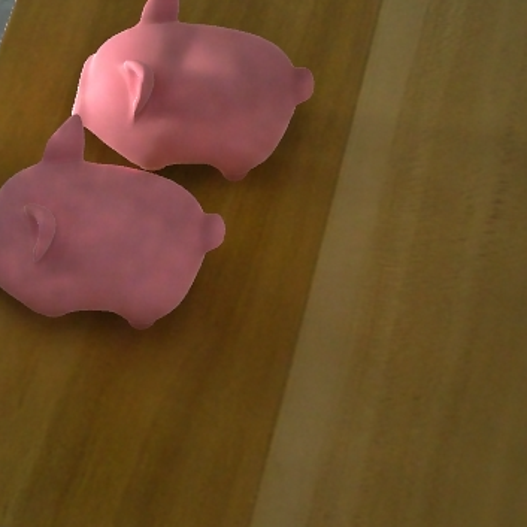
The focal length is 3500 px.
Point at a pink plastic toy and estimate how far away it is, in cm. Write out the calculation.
Pixel: (250, 87)
Edge pixels: (109, 39), (273, 150)
Size in pixels = sqrt((273 - 109)^2 + (150 - 39)^2) = 198 px
Real size ≈ 4.1 cm
Distance from the camera = focal length * real size / size in pixels = 3500 * 4.1 / 198 = 72.5 cm
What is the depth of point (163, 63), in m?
0.72
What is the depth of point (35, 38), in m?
0.76
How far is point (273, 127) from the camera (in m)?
0.72
